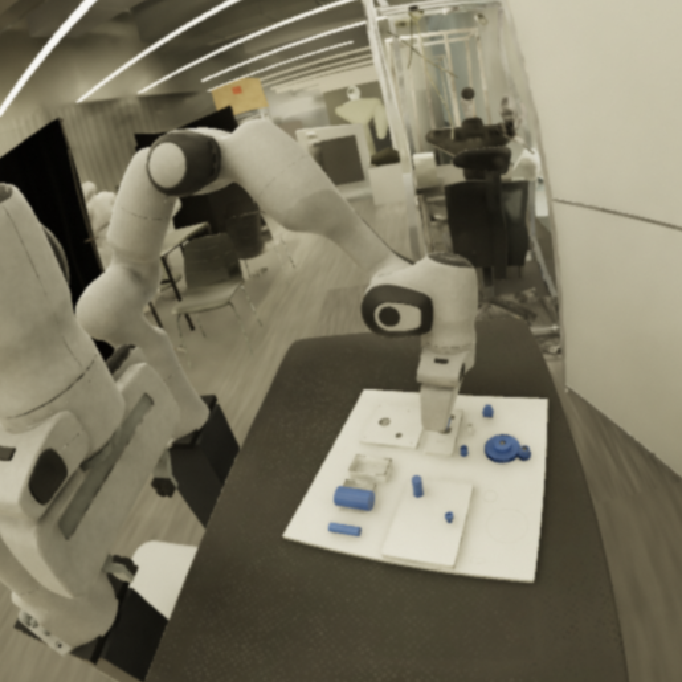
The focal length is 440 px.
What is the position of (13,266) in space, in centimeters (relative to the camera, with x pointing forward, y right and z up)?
(18.7, -17.7, 3.8)

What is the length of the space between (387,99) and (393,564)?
174.4 centimetres

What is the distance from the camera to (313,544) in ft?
2.033

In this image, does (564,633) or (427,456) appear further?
(427,456)

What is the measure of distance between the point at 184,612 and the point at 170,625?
0.106 feet

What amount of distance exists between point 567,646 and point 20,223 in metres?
0.660

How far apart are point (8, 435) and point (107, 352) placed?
84.16 inches

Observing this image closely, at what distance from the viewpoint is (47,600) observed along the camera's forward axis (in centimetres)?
44.2

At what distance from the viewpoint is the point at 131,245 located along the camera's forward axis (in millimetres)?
689

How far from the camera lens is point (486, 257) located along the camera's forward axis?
2243 millimetres

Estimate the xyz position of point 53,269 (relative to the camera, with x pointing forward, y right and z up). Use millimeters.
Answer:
(218, -172, 41)

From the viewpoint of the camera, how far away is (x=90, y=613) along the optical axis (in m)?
0.493

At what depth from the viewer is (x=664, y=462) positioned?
125.3 centimetres

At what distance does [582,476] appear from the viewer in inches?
23.67

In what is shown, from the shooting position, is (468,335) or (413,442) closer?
(468,335)

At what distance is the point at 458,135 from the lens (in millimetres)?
2159

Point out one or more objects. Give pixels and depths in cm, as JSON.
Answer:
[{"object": "office chair", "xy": [480, 228], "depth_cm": 217.0}, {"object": "white task board", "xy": [419, 534], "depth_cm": 57.9}, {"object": "grey chair", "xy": [228, 298], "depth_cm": 251.4}]
